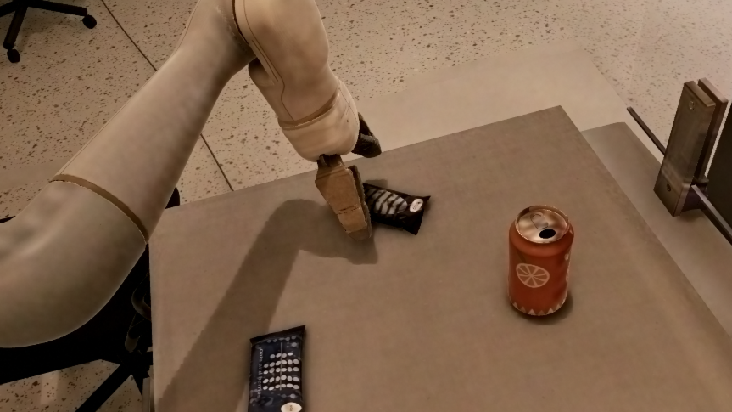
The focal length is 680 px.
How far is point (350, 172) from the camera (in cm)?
78.4
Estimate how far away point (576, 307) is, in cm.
78.1
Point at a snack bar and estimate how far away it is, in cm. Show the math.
Position in the image: (269, 401)
Endpoints: (249, 374), (301, 374)
Size in pixels = 301 - 249 = 52 px
Actual size ~ 6.0 cm
Distance = focal length * actual size / size in pixels = 680 * 6.0 / 52 = 78.5 cm
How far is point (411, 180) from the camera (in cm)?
94.9
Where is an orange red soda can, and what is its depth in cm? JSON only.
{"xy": [550, 235], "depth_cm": 69.9}
